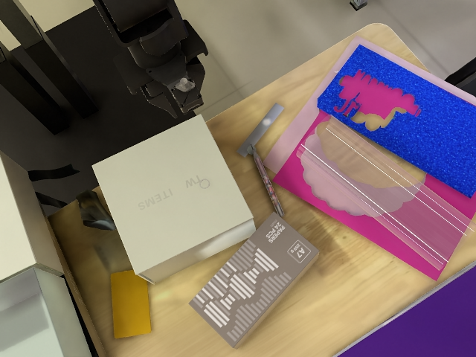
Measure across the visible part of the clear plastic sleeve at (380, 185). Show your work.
Actual size ≈ 28.5 cm
Endpoints: (312, 130), (459, 249)
Size in the image = √((459 − 312)² + (249 − 130)²) = 189 px
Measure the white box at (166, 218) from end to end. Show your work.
Actual size ≈ 21.1 cm
Endpoints: (131, 146), (190, 266)
Size in the image = √((190 − 131)² + (266 − 146)²) = 134 px
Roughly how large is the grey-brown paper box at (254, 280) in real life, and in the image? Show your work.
Actual size ≈ 18.9 cm
Endpoints: (211, 327), (298, 233)
Size in the image = √((298 − 211)² + (327 − 233)²) = 128 px
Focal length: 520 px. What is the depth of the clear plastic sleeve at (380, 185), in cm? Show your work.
Depth = focal length × actual size / size in the image = 520 × 28.5 / 189 = 78.4 cm
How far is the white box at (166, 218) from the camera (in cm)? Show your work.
Depth = focal length × actual size / size in the image = 520 × 21.1 / 134 = 81.9 cm
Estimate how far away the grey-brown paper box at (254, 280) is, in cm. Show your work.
Depth = focal length × actual size / size in the image = 520 × 18.9 / 128 = 76.8 cm
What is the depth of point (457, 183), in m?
0.85
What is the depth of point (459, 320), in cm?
77.7
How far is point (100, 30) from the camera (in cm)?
160.1
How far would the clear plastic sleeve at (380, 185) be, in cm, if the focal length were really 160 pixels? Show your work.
Depth = focal length × actual size / size in the image = 160 × 28.5 / 189 = 24.1 cm
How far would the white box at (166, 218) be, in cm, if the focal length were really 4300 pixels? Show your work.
Depth = focal length × actual size / size in the image = 4300 × 21.1 / 134 = 677.1 cm
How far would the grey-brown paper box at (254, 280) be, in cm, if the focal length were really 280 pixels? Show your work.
Depth = focal length × actual size / size in the image = 280 × 18.9 / 128 = 41.3 cm
